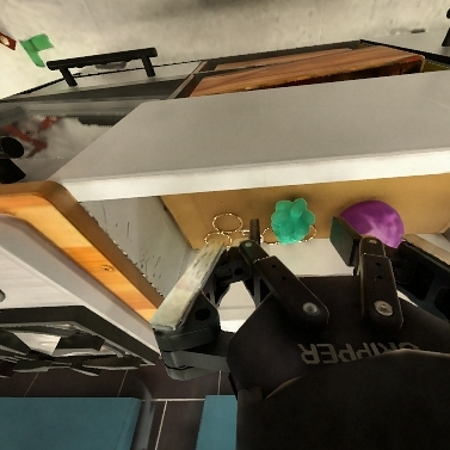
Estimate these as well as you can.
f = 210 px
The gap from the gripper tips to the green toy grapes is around 2.3 cm.
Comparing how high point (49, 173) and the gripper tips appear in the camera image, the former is higher.
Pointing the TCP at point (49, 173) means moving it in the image up.
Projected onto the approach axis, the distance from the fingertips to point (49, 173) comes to 2.4 cm.
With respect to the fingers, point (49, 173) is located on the left.
